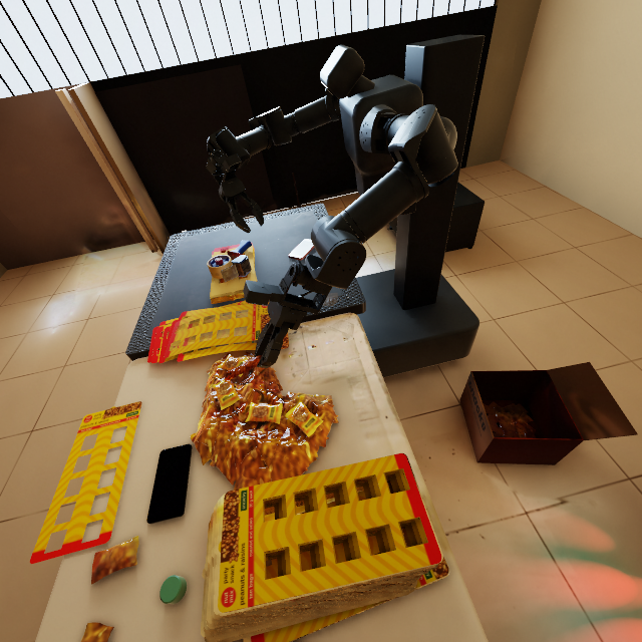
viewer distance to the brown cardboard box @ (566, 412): 1.182 meters.
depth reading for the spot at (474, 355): 1.693 meters.
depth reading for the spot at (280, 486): 0.548 meters.
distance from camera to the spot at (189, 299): 1.139 meters.
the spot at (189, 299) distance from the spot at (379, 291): 0.991 meters.
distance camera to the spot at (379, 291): 1.696 meters.
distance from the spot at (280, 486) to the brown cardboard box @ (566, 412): 1.201 meters.
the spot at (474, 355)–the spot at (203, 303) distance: 1.427 meters.
